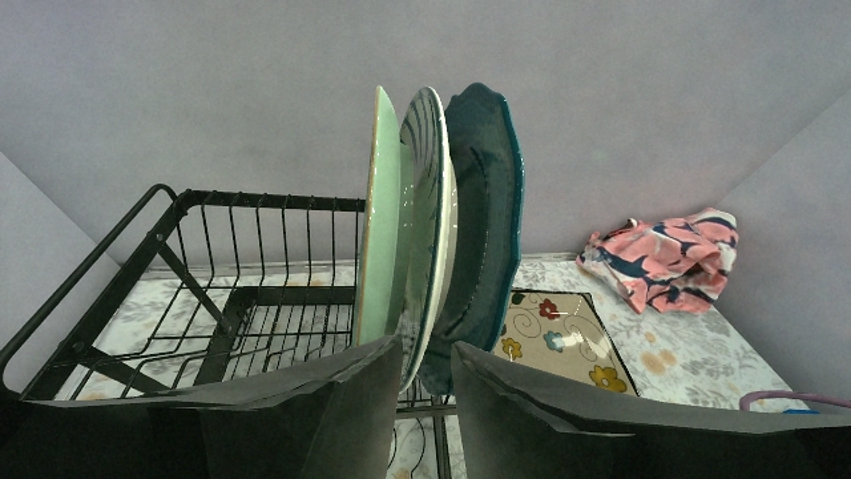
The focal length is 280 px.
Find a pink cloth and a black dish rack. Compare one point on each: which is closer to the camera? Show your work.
Pink cloth: at (702, 246), depth ≈ 52.2 cm
Black dish rack: at (75, 347), depth ≈ 17.4 cm
Depths: 17.4 < 52.2
Closer to the camera: black dish rack
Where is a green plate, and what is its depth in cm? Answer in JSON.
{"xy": [383, 253], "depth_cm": 11.6}
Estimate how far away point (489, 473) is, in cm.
4.6
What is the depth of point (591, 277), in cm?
61.7
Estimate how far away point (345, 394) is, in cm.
3.6
